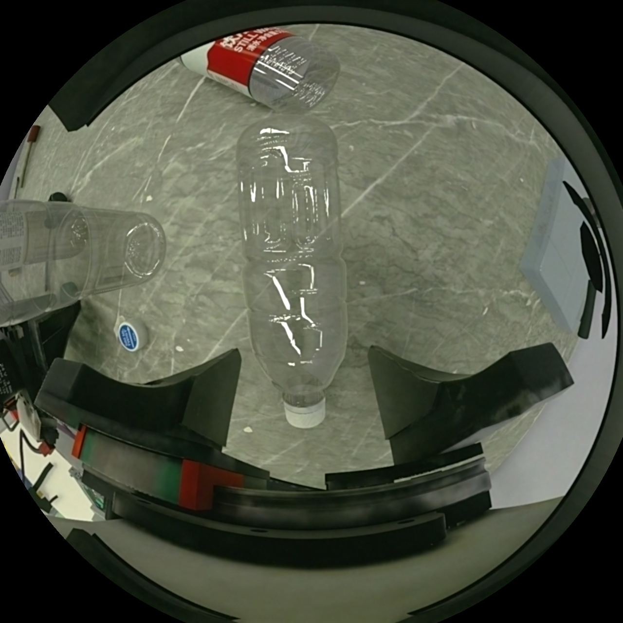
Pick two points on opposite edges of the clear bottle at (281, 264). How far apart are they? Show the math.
Actual size ≈ 5.6 cm
Endpoints: (243, 266), (344, 261)
Apparent size = √((344 − 243)² + (266 − 261)²) = 101 px
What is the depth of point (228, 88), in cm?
12.9
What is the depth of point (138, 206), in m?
0.155
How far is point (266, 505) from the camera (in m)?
0.026
